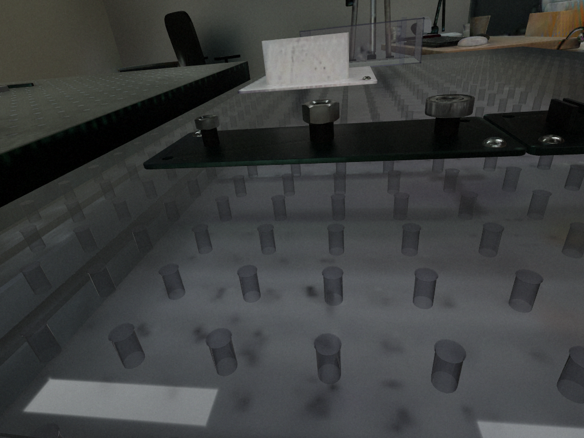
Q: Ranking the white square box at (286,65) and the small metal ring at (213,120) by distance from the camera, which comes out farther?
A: white square box
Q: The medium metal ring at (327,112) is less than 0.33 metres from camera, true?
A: yes
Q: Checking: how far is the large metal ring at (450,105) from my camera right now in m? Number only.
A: 0.173
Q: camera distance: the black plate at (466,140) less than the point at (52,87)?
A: yes
